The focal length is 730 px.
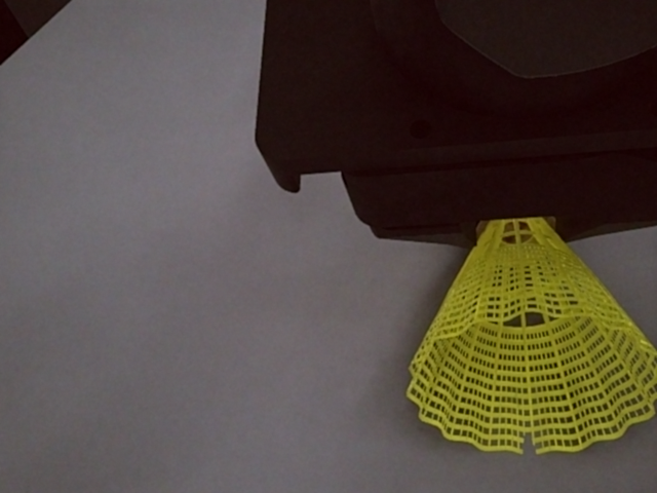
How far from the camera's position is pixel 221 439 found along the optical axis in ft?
0.702

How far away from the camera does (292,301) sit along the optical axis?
23.4 centimetres

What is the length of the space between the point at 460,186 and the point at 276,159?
1.42 inches

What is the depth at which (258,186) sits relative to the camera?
0.849 feet

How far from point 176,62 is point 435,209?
18.3 cm

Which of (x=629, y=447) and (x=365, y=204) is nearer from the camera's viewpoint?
(x=365, y=204)

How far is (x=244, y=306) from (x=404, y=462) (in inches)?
2.79

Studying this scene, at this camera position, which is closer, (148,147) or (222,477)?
(222,477)

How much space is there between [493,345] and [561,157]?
0.307 ft

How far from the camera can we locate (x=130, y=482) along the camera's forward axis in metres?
0.211

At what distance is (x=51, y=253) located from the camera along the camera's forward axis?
0.256 meters

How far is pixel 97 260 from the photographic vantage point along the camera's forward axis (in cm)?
25.2

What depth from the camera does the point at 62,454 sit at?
0.715ft

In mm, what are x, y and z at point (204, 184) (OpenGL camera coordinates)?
(-45, 22, -262)

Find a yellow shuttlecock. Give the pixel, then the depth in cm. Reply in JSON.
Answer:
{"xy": [509, 239], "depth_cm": 21.9}

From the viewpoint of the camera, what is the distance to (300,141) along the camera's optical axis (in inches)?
5.26

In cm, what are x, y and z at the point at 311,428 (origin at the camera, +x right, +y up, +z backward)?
(-0.5, -5.3, -21.2)

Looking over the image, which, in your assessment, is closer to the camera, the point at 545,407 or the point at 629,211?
the point at 629,211
